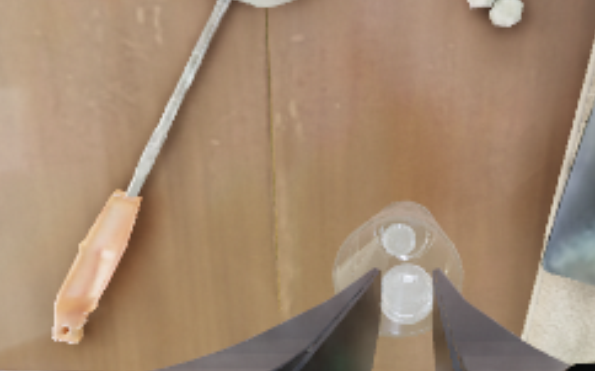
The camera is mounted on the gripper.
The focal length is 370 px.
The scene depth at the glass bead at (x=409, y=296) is 11 centimetres.
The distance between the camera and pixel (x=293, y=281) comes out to 23 centimetres.
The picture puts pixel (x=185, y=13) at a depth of 22 centimetres.
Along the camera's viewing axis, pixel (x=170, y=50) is 23 centimetres out.
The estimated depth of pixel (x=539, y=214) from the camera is 17 centimetres.
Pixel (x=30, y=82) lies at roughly 26 centimetres from the camera.
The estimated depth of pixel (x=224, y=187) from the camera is 24 centimetres.
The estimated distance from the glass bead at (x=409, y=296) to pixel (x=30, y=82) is 24 centimetres.
